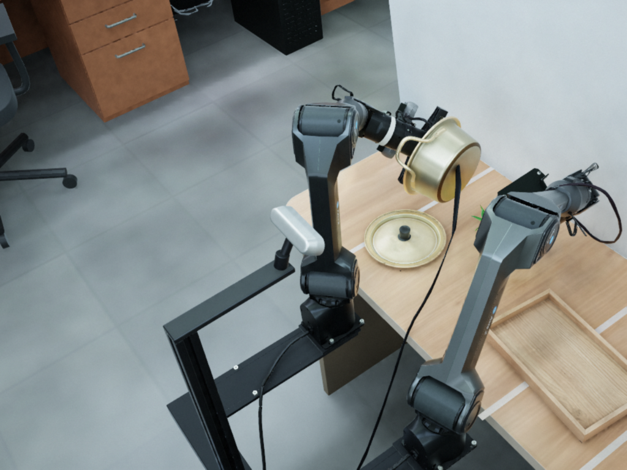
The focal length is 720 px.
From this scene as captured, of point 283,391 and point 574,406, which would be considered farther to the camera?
point 283,391

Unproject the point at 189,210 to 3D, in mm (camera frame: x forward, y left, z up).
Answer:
(2744, 474, 95)

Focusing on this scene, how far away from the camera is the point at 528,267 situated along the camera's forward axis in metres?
1.00

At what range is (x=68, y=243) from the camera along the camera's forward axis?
2679 millimetres

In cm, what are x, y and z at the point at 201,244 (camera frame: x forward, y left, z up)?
(260.6, 40.8, -3.4)

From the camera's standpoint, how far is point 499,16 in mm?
1345

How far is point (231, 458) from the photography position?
106.0cm

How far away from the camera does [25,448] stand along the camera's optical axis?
2.08 meters

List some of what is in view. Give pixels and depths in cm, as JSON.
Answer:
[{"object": "gold pot lid", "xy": [390, 234], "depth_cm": 149.7}, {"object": "wooden tray", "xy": [549, 328], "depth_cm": 129.4}]

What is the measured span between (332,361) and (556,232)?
1083mm

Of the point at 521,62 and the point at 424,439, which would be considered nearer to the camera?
the point at 424,439

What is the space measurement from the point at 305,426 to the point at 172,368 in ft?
1.56

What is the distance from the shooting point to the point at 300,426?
204.5 centimetres

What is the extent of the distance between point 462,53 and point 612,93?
379 mm

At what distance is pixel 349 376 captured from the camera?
83.17 inches

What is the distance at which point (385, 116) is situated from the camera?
1362mm

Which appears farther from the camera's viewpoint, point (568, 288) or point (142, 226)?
point (142, 226)

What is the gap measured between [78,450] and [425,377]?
1361mm
